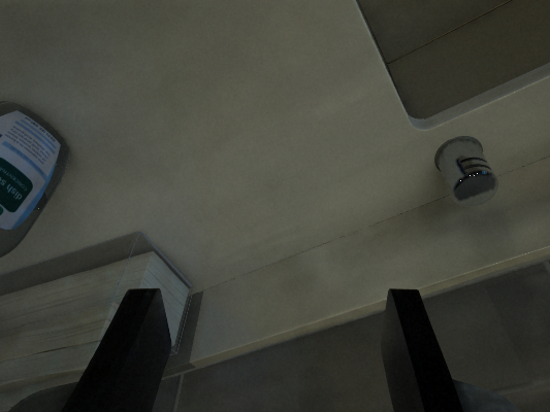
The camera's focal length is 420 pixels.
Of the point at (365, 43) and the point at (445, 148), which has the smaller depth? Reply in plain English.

Of the point at (365, 43) and the point at (445, 148), the one in front from the camera's view is the point at (365, 43).

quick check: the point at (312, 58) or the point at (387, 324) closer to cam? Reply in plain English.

Of the point at (312, 58) and the point at (387, 324), the lower depth value goes to the point at (387, 324).

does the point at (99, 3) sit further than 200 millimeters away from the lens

yes

